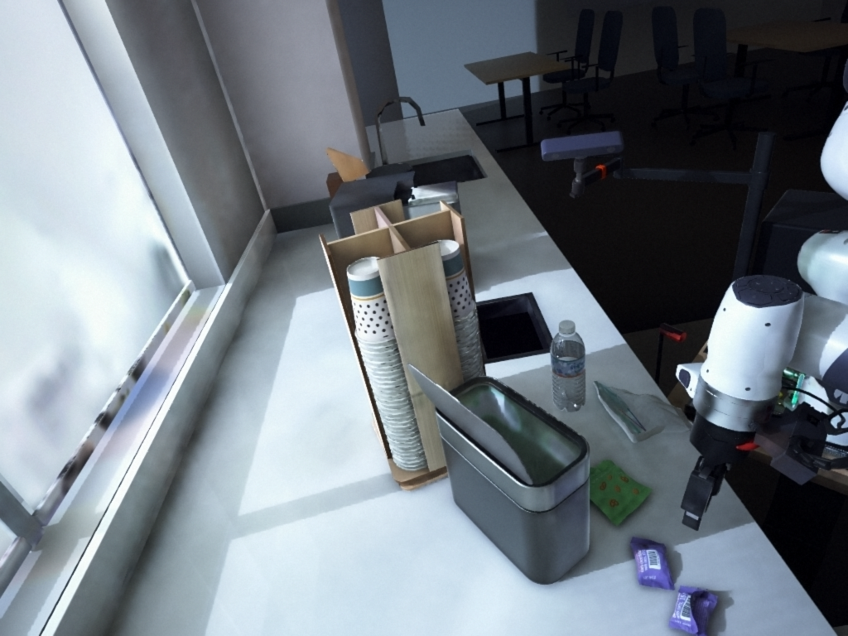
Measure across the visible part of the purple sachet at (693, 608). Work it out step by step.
Real size ≈ 5.7 cm
Endpoints: (687, 631), (699, 589)
Apparent size = √((699 − 687)² + (631 − 589)²) = 44 px
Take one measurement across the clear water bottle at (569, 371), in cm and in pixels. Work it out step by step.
Real size ≈ 6.4 cm
Endpoints: (551, 371), (585, 371)
Apparent size = 585 − 551 = 34 px
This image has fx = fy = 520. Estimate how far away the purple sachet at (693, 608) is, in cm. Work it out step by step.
Distance from the camera = focal length × real size ÷ apparent size = 520 × 5.7 ÷ 44 = 67.4 cm
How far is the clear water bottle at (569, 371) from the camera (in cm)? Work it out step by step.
Distance from the camera = focal length × real size ÷ apparent size = 520 × 6.4 ÷ 34 = 97.9 cm
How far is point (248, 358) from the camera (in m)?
1.436
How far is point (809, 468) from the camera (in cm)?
58.4
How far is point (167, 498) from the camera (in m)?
1.049
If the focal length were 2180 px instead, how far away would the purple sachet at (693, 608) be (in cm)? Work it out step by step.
Distance from the camera = focal length × real size ÷ apparent size = 2180 × 5.7 ÷ 44 = 282.4 cm
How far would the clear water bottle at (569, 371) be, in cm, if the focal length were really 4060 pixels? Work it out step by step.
Distance from the camera = focal length × real size ÷ apparent size = 4060 × 6.4 ÷ 34 = 764.2 cm
